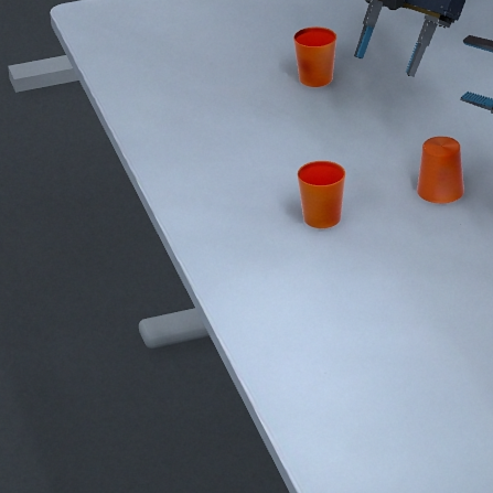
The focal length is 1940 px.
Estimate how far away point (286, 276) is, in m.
2.691
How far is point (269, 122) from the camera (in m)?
3.038
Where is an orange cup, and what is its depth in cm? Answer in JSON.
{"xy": [310, 57], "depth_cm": 308.5}
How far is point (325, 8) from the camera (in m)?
3.347
